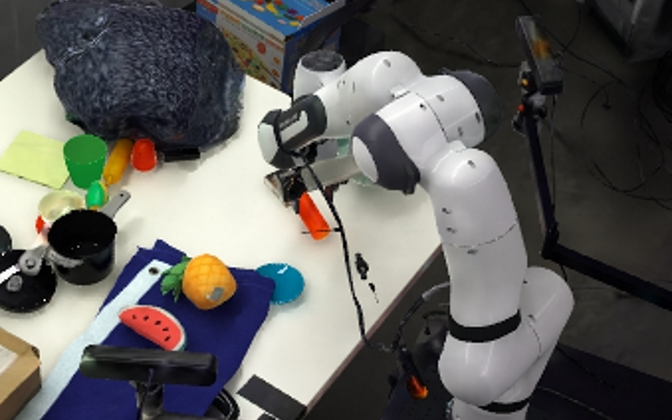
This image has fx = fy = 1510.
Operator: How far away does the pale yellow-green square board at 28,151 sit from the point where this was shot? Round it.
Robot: That's 9 feet.
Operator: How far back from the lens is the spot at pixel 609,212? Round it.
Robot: That's 13 feet.
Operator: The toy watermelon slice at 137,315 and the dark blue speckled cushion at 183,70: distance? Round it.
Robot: About 2 feet apart.
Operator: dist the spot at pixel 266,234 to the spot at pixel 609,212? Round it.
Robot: Close to 5 feet.
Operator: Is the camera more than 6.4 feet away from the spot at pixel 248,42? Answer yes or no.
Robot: yes
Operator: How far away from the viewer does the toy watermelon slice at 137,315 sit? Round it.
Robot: Somewhere near 8 feet.
